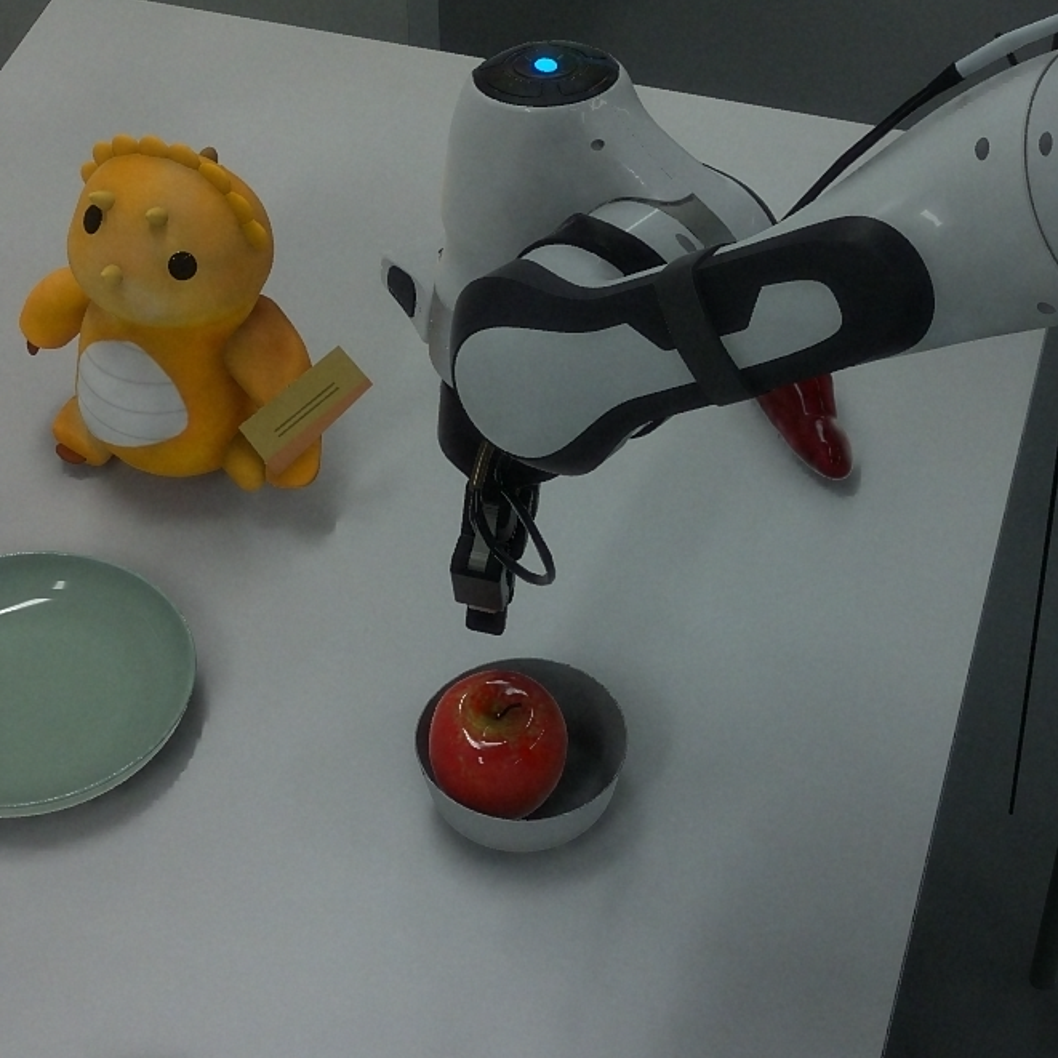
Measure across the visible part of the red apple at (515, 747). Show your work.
Real span ≈ 7.6 cm
Edge pixels: (430, 726), (564, 759)
Span in the image = √((564 - 430)² + (759 - 726)²) = 138 px
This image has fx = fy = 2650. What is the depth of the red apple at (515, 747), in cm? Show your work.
Depth = focal length · real span / span in the image = 2650 · 7.6 / 138 = 145.9 cm
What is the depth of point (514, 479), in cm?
136.7
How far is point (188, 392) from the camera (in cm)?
160.1
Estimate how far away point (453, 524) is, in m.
1.66
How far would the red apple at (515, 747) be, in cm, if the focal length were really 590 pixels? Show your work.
Depth = focal length · real span / span in the image = 590 · 7.6 / 138 = 32.5 cm
